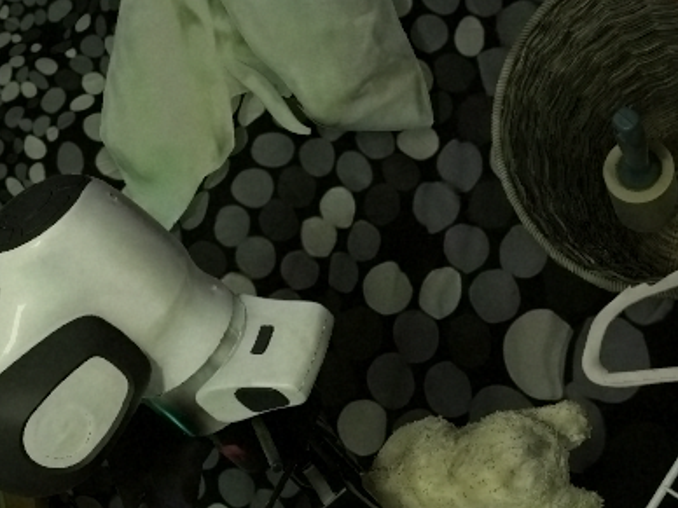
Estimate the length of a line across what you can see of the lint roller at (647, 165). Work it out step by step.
Actual size ~ 6.2 cm
Edge pixels: (604, 180), (672, 158)
Apparent size = sqrt((672 - 604)**2 + (180 - 158)**2) = 71 px
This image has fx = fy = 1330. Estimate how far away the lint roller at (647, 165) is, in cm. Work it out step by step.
Distance from the camera = focal length * actual size / apparent size = 1330 * 6.2 / 71 = 116.1 cm
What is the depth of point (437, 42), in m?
1.366
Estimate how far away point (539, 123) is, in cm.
113.4
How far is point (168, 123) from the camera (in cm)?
135.2
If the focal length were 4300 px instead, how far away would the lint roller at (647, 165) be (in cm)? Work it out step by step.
Distance from the camera = focal length * actual size / apparent size = 4300 * 6.2 / 71 = 375.5 cm
